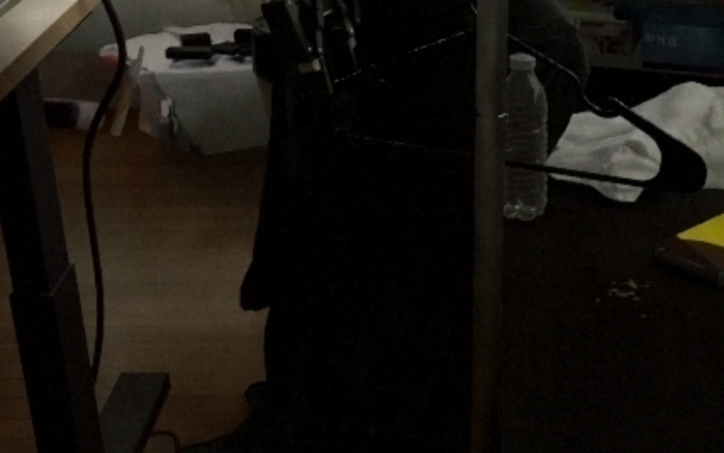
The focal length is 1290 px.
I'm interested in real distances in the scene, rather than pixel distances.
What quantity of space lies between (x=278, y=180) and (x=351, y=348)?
265 mm

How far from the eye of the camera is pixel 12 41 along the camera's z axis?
1.338 metres

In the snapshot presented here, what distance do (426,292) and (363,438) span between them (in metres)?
0.222

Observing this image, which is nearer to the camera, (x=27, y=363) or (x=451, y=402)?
(x=27, y=363)

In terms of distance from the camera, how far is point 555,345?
1.280m

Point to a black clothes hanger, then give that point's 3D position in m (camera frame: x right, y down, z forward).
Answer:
(673, 173), at (0.276, -0.047, 1.126)

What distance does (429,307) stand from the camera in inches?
70.38

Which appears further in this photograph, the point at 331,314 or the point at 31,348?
the point at 331,314

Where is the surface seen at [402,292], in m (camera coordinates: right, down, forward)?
(0.057, 0.093, 1.816)

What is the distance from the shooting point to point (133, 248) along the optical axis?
2.570 m

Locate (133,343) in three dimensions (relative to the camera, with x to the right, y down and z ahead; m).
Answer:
(-0.389, 0.200, 2.228)

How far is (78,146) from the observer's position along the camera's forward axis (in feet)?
10.117

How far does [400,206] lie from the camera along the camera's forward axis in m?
1.765

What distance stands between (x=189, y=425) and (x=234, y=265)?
1.787 feet

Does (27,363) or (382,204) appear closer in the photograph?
(27,363)

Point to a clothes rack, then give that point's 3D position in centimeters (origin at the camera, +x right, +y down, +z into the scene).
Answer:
(489, 90), at (10.1, -10.8, 102.3)

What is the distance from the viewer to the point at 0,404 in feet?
6.783

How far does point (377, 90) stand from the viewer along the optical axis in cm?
168.7

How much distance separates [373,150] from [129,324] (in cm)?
76.0
